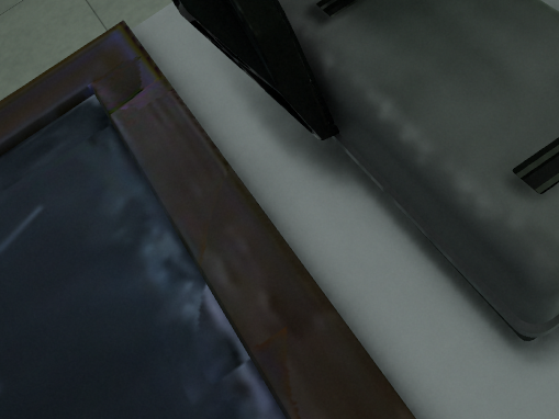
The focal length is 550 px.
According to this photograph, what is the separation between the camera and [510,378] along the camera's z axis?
117mm

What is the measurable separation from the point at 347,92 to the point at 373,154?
1.4 centimetres

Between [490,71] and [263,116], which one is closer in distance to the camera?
[490,71]

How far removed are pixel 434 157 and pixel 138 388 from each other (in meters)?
0.096

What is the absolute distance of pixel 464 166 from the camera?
103mm

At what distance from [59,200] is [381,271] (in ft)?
0.374

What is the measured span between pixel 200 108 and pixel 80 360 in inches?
3.73

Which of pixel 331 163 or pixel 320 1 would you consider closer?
pixel 320 1

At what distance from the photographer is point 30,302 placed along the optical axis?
0.173 m

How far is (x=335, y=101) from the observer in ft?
0.431

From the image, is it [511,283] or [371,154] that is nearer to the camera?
[511,283]

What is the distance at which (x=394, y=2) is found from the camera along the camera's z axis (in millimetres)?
135

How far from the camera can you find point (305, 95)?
13.0 centimetres

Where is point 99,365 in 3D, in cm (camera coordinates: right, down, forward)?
(-4.9, 4.4, 15.2)

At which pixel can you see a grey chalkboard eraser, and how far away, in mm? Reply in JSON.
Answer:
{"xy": [426, 109], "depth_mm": 114}

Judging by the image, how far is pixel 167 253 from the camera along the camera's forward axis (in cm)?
16.6

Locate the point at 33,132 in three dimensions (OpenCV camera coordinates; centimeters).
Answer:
(-9.0, -2.7, 21.9)

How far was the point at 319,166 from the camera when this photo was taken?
170 mm
